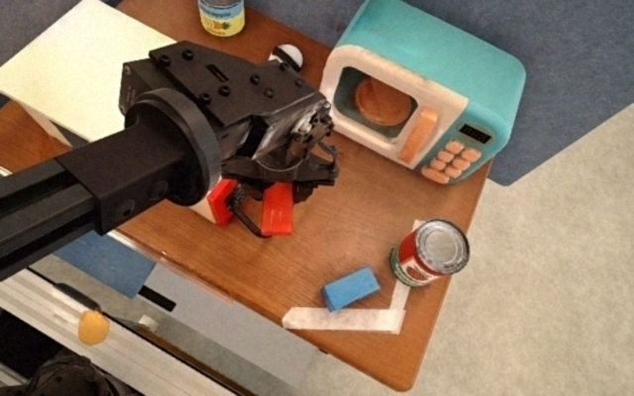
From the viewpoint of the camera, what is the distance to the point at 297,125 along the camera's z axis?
19.5cm

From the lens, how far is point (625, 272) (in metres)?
1.26

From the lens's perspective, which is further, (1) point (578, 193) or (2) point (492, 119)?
(1) point (578, 193)

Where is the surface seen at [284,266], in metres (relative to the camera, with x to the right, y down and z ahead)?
(-0.038, 0.081, 0.443)

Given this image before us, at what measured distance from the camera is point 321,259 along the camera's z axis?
452 mm

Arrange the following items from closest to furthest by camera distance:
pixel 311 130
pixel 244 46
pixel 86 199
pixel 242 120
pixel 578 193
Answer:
pixel 86 199 < pixel 242 120 < pixel 311 130 < pixel 244 46 < pixel 578 193

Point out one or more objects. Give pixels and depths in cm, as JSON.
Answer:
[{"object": "blue block", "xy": [367, 281], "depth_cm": 42.2}]

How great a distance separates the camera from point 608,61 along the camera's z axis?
0.42 metres

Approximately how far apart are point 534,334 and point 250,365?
84.9 centimetres

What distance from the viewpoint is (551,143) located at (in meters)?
0.54

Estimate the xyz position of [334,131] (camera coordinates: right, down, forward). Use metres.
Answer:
(0.024, -0.094, 0.525)

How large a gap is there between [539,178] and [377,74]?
121.8cm

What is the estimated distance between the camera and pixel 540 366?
3.612 ft

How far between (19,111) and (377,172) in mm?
464

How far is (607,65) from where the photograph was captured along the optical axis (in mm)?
421

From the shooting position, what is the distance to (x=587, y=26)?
0.40 m

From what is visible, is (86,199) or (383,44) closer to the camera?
(86,199)

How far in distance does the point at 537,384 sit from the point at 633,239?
0.66 metres
